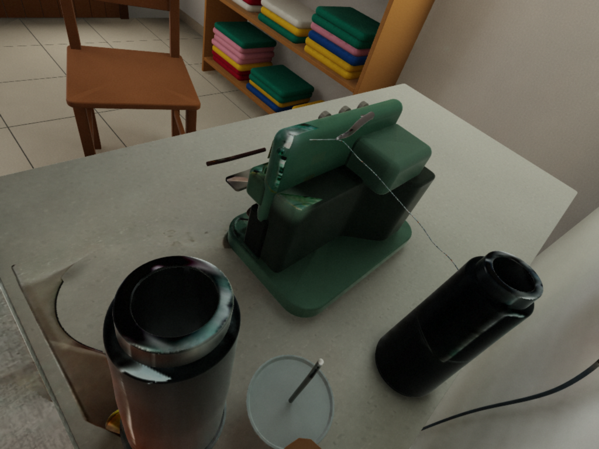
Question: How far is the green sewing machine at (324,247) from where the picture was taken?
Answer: 46.1 cm.

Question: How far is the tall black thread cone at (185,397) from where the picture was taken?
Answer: 15.1 cm.

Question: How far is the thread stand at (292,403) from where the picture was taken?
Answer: 30.2 cm.

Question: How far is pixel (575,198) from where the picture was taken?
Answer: 137.4 cm.

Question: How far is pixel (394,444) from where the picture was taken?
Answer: 33.6 cm.

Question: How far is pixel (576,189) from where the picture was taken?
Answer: 136.0 cm.

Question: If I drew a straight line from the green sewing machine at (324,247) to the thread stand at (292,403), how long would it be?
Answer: 20.9 cm.

